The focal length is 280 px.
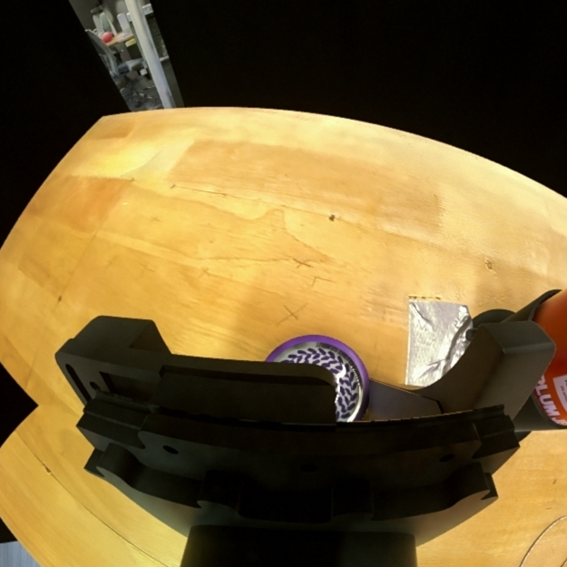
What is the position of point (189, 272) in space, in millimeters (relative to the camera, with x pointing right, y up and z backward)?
(-73, 8, -208)

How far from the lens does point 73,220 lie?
25.5 centimetres

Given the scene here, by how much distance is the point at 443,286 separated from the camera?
0.18 meters

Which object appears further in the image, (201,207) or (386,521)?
(201,207)

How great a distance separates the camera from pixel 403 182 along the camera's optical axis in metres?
0.23

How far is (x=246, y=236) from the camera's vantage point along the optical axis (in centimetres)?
21.6

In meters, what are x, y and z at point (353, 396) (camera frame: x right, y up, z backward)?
(0.041, -0.067, -0.151)

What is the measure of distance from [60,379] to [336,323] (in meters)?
0.24

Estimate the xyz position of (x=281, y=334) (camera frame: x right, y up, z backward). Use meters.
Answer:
(-0.001, -0.033, -0.181)

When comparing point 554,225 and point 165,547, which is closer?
point 165,547

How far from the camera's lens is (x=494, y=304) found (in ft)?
0.56

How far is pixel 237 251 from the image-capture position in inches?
8.29

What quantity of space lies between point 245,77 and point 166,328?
59.6 centimetres

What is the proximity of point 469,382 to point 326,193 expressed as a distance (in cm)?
20.0

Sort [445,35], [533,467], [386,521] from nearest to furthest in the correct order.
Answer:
[386,521]
[533,467]
[445,35]

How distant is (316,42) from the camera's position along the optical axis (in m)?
0.38

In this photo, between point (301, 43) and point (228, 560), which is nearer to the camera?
point (228, 560)

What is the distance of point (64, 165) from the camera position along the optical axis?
31.7cm

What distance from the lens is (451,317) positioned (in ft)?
0.56

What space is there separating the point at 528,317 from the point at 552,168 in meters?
0.59

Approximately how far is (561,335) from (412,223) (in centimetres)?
15.1

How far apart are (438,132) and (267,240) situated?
0.46 meters

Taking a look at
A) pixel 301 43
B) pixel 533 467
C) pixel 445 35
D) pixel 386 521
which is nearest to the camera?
pixel 386 521
